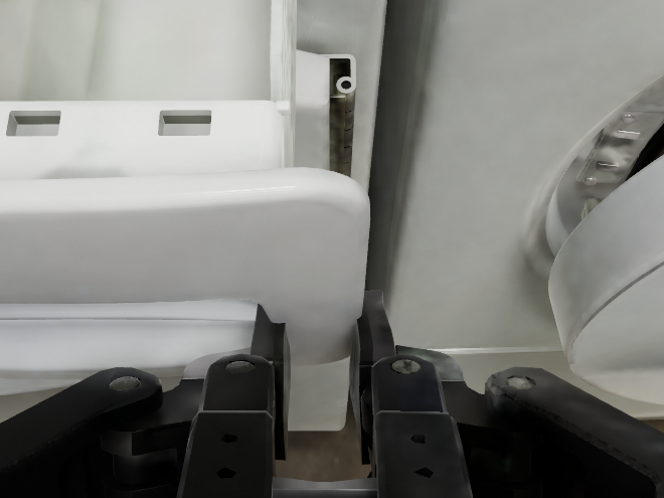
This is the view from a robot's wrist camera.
How far does point (x=177, y=42) lie from the point of view of this shot?

About 22.3 centimetres

What's the spatial distance between point (x=177, y=42) and point (x=32, y=491)?

About 12.7 centimetres

Report the depth value at point (x=628, y=264).

About 37.6 centimetres

Who's closer to the camera, point (x=569, y=450) or point (x=447, y=374)?

Point (x=569, y=450)

Tell me how far into the scene point (x=32, y=491) sits, measured from the camera.

About 13.0 centimetres

Range to point (x=118, y=335)?

About 20.4 centimetres

What depth would a depth sensor at the camera report for point (x=629, y=200)?

About 37.5 centimetres

So how far is point (x=569, y=450) from point (x=118, y=335)?

About 10.8 centimetres

